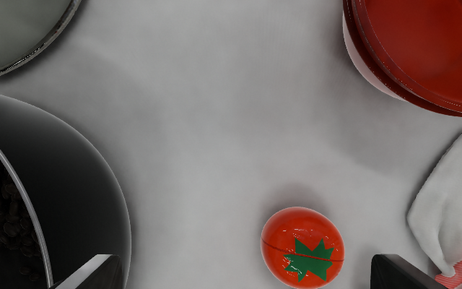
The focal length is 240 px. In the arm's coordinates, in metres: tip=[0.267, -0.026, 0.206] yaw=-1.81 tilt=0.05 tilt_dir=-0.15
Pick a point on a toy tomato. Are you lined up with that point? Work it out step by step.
Toy tomato: at (320, 253)
Where the gripper would land: (237, 202)
Offset right in the picture ~ 0.056 m
Offset up in the picture ~ -0.026 m
Picture right, in the arm's axes = (cos(yaw), sin(yaw)) = (cos(-1.81), sin(-1.81)) = (-0.237, -0.972)
Picture up, in the arm's axes = (-sin(yaw), cos(yaw)) = (0.972, -0.237)
Move = offset right * picture right + offset up * picture up = 0.056 * (-0.237, -0.972) + (-0.026) * (0.972, -0.237) = (-0.039, -0.048) m
New position = tip + move = (0.267, -0.026) + (-0.039, -0.048) = (0.228, -0.074) m
Distance to move = sqrt((-0.039)**2 + (-0.048)**2) = 0.062 m
Lined up (within 0.02 m)? 0.062 >= 0.02, so no
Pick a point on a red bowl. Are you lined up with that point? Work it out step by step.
Red bowl: at (354, 38)
Where the gripper would land: (237, 202)
Offset right in the picture ~ 0.075 m
Offset up in the picture ~ 0.116 m
Picture right, in the arm's axes = (cos(yaw), sin(yaw)) = (cos(-1.81), sin(-1.81)) = (-0.237, -0.972)
Picture up, in the arm's axes = (-sin(yaw), cos(yaw)) = (0.972, -0.237)
Move = offset right * picture right + offset up * picture up = 0.075 * (-0.237, -0.972) + 0.116 * (0.972, -0.237) = (0.095, -0.100) m
New position = tip + move = (0.267, -0.026) + (0.095, -0.100) = (0.362, -0.126) m
Distance to move = sqrt(0.095**2 + (-0.100)**2) = 0.138 m
Lined up (within 0.02 m)? 0.138 >= 0.02, so no
